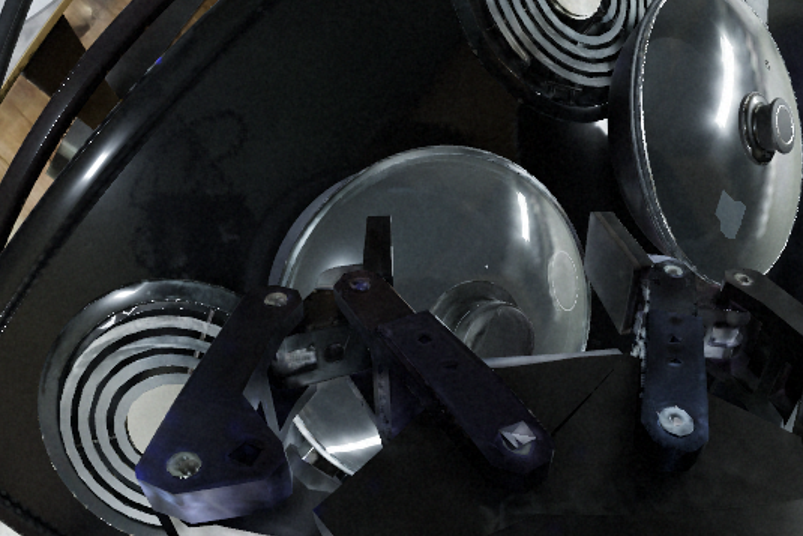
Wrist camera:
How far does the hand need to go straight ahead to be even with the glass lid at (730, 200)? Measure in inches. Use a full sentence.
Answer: The along-axis distance from the fingertips to the glass lid at (730, 200) works out to 7.1 inches.
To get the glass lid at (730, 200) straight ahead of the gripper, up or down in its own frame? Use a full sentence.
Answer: For pointing at the glass lid at (730, 200), the required vertical shift in gripper coordinates is down.
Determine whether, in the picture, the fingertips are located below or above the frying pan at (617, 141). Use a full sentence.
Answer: The fingertips appear below the frying pan at (617, 141) in the picture.
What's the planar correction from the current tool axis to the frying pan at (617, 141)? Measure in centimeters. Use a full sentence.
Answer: To line the gripper up with the frying pan at (617, 141) in its own frame, it should move 13.5 centimeters right and 3.2 centimeters down.
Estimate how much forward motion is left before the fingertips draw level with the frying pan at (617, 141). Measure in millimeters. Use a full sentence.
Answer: For the fingertips to be even with the frying pan at (617, 141), the arm must advance 213 millimeters.
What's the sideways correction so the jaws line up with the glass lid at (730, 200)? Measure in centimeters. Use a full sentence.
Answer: With respect to the gripper tips, the lateral displacement of the glass lid at (730, 200) is 22.7 centimeters right.
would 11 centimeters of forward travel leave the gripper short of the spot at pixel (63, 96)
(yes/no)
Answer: Yes
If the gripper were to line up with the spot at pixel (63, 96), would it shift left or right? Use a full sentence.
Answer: In the photo, the spot at pixel (63, 96) is found to the left of the gripper.
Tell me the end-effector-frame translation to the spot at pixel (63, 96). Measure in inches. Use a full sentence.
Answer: Measured from the fingertips in the gripper frame, the spot at pixel (63, 96) lies 10.6 inches left, 0.7 inches up and 7.3 inches forward.
